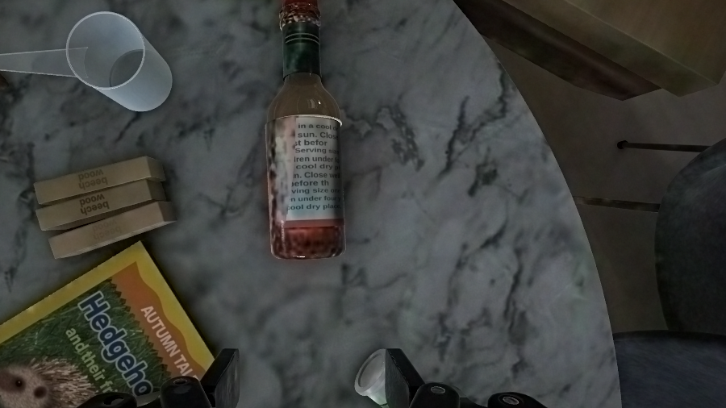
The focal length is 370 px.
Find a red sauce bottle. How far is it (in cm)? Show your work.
Position in the image: (298, 159)
Opposite edges: (299, 2), (308, 259)
Span in pixels = √((308 − 299)² + (259 − 2)²) = 257 px
Real span ≈ 16.2 cm
Distance from the camera = focal length × real span ÷ span in pixels = 370 × 16.2 ÷ 257 = 23.3 cm
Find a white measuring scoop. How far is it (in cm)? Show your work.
Position in the image: (98, 45)
Opposite edges: (80, 79), (100, 11)
Span in pixels = √((100 − 80)² + (79 − 11)²) = 71 px
Real span ≈ 4.2 cm
Distance from the camera = focal length × real span ÷ span in pixels = 370 × 4.2 ÷ 71 = 21.9 cm
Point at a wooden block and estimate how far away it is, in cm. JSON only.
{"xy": [153, 172], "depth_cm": 24.8}
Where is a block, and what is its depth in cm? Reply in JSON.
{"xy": [80, 241], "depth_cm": 24.1}
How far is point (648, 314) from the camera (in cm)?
103.8
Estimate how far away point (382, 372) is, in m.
0.238
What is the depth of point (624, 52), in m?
0.322
